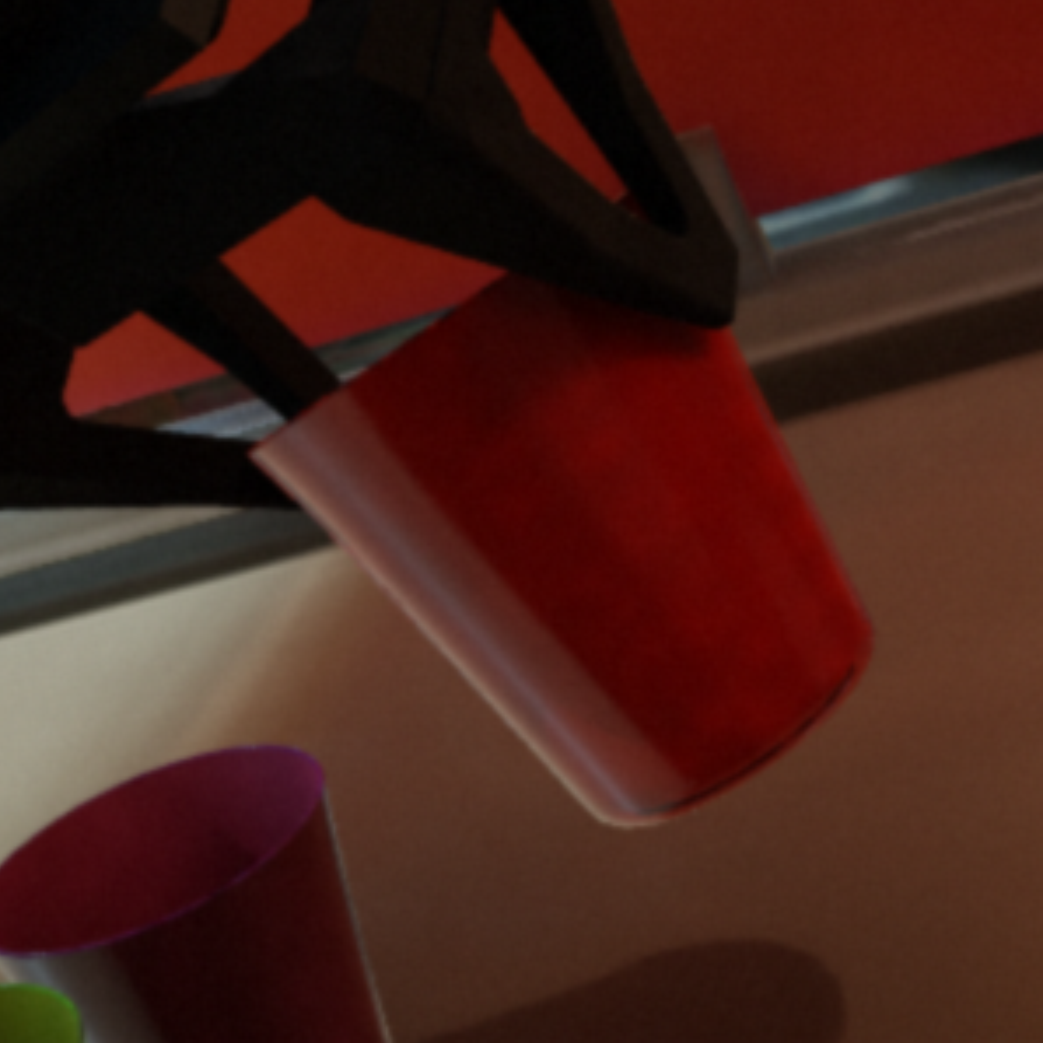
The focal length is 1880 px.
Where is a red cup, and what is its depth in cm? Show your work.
Position in the image: (659, 628)
Opposite edges: (427, 328), (813, 731)
Size in the image = √((813 - 427)² + (731 - 328)²) = 558 px
Real size ≈ 8.2 cm
Depth = focal length × real size / size in the image = 1880 × 8.2 / 558 = 27.6 cm
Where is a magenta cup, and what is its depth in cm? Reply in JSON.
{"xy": [159, 936], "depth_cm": 35.7}
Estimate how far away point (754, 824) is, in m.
0.49
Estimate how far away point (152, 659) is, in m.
0.76
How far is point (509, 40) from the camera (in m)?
0.79
